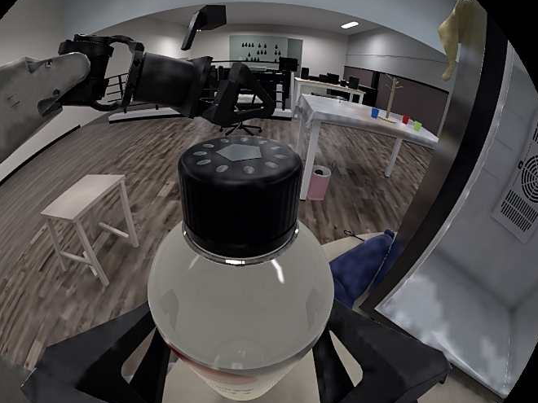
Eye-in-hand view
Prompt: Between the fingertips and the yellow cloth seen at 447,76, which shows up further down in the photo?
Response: The fingertips

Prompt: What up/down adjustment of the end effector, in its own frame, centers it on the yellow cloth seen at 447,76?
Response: Up 20.3 centimeters

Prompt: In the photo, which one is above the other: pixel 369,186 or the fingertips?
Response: Pixel 369,186

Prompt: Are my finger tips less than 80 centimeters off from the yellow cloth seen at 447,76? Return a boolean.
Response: True

